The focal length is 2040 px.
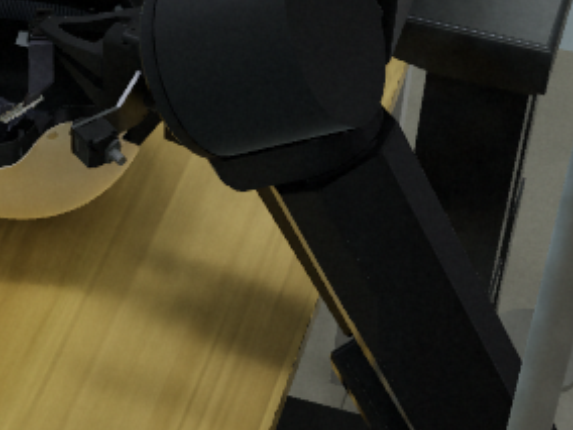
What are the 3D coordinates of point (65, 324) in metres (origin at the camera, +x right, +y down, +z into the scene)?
(-0.173, 0.085, 1.598)

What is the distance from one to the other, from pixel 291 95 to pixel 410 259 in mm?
151

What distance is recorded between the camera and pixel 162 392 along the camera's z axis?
155.5cm

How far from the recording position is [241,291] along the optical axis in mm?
1637

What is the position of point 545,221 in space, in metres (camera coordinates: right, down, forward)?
(0.352, 0.008, 2.795)

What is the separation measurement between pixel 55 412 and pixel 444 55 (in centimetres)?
41.7

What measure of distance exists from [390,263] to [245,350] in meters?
0.355

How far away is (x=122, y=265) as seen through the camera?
1648mm

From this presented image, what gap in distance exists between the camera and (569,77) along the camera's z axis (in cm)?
301.6

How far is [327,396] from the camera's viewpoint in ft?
8.336

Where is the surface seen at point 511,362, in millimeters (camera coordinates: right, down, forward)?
(146, 96, 1331)

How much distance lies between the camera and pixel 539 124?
2.938 metres

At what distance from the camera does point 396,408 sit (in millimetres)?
1370

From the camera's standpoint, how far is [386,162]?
123.1 cm

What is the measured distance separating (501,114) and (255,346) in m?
0.317

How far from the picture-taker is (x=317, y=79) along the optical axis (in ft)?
3.847
